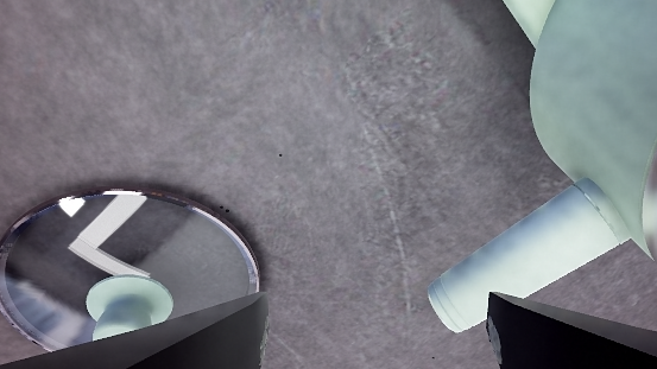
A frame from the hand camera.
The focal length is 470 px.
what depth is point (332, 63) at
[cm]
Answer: 25.4 cm
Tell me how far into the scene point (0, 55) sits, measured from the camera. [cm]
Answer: 23.0 cm
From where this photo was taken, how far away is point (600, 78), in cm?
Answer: 16.5 cm
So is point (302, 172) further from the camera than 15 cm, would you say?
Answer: yes
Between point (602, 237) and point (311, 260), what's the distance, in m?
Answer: 0.194 m
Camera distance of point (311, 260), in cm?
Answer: 33.2 cm
